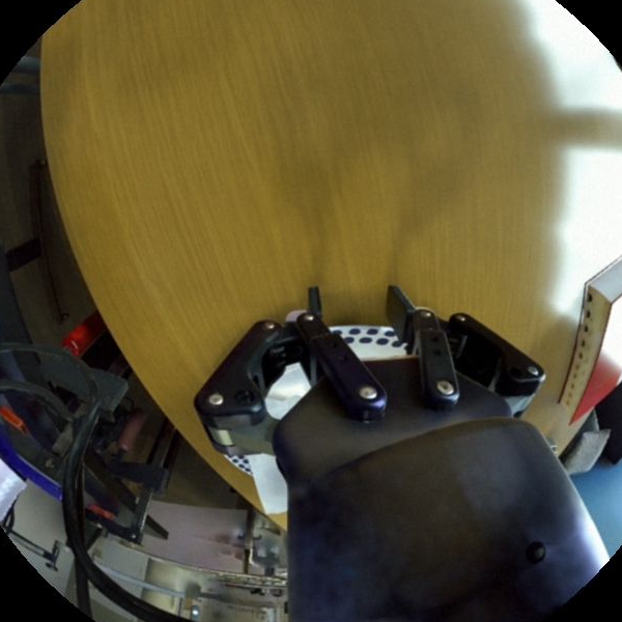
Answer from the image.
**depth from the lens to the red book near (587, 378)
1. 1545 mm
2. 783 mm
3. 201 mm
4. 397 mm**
3

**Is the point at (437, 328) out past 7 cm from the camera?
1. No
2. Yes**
2

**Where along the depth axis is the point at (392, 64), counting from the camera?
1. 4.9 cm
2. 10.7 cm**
2

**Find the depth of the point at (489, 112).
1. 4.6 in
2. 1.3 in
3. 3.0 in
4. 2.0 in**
1

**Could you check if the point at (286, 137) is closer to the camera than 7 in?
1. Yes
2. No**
1

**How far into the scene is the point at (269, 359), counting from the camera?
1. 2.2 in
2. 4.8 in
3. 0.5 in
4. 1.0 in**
2

